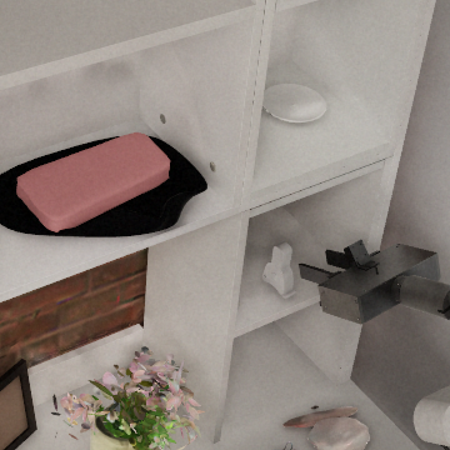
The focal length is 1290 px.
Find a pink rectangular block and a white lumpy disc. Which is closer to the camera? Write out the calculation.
Pink rectangular block: at (85, 179), depth ≈ 174.2 cm
White lumpy disc: at (339, 433), depth ≈ 220.0 cm
Compare the depths: 174.2 < 220.0
Closer to the camera: pink rectangular block
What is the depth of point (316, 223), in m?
2.162
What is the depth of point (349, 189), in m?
2.051
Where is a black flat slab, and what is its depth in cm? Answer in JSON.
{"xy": [179, 190], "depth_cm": 179.9}
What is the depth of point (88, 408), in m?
2.037
